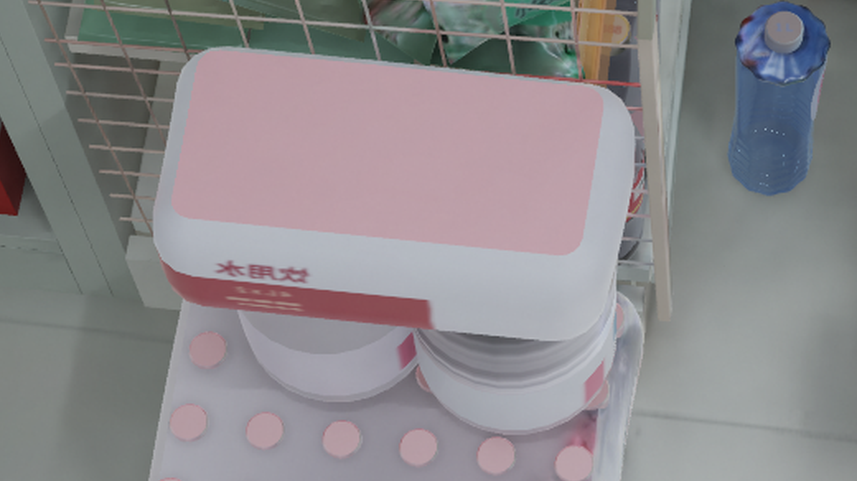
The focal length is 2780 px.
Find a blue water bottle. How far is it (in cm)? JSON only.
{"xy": [763, 119], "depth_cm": 242.4}
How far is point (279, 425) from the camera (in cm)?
228.9
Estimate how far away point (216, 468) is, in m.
2.283
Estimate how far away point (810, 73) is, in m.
2.352
